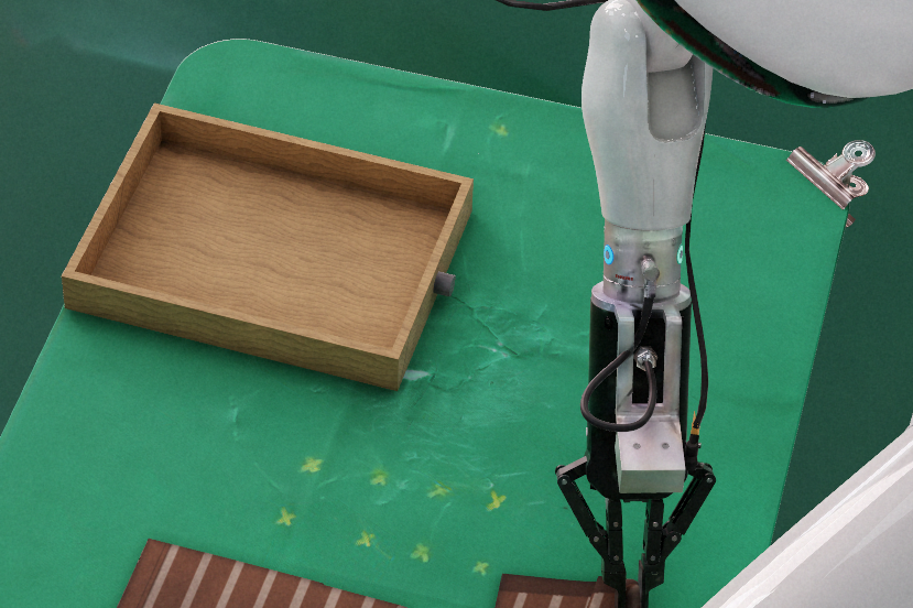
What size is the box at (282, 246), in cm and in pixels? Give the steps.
Physical size ≈ 29.9 cm
Opposite edges: (101, 202), (453, 289)
Apparent size = √((453 − 101)² + (289 − 202)²) = 363 px
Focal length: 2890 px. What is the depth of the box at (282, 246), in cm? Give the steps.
Depth = focal length × physical size ÷ apparent size = 2890 × 29.9 ÷ 363 = 238.0 cm
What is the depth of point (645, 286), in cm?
201.0
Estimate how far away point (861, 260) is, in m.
3.341
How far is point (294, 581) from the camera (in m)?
2.160
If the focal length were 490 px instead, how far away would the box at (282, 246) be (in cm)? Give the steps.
Depth = focal length × physical size ÷ apparent size = 490 × 29.9 ÷ 363 = 40.4 cm
